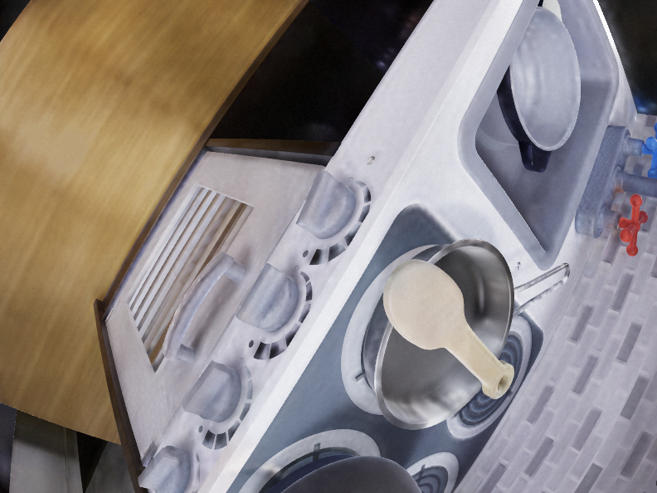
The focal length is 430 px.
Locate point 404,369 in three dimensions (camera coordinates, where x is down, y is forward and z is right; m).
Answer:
(0.079, 0.264, 0.049)

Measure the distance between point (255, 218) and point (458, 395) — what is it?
21.8 centimetres

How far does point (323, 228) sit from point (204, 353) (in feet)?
0.469

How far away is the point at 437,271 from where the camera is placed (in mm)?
210

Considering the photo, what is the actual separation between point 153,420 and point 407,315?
249 millimetres

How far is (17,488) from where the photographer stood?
1.680ft

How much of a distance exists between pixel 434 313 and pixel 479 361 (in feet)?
0.212

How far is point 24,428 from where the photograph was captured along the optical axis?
0.665 meters

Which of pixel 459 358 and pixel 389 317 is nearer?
pixel 389 317

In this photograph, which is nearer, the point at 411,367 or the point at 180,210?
the point at 411,367

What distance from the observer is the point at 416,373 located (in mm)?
272

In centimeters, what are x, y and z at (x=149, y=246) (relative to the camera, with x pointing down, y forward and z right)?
(-0.1, 56.1, -24.8)

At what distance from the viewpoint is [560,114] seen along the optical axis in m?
0.357

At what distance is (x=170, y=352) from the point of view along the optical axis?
1.017ft

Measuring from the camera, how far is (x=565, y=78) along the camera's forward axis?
0.348m

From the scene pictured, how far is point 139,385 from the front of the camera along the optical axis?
374 mm

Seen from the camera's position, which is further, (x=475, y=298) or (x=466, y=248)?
(x=475, y=298)
